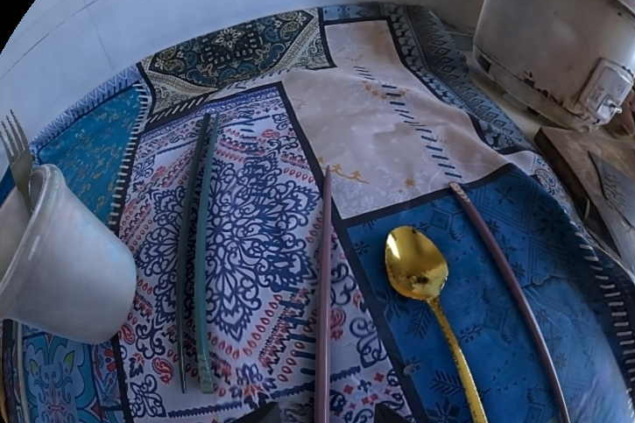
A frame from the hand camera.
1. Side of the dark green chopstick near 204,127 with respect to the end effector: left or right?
Confirmed: left.
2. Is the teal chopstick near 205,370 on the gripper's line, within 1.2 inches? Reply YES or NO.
NO
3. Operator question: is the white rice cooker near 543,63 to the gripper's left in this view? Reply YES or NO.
NO
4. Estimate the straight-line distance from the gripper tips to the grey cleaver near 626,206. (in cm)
Looks like 35.7 centimetres.
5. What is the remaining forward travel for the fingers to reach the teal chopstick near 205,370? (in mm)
About 39 millimetres along the axis.
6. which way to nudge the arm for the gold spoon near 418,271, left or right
Pretty sure it's right.
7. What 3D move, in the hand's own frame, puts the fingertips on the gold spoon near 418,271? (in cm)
It's 5.4 centimetres to the right, 4.3 centimetres up and 7.6 centimetres forward in the gripper's frame.
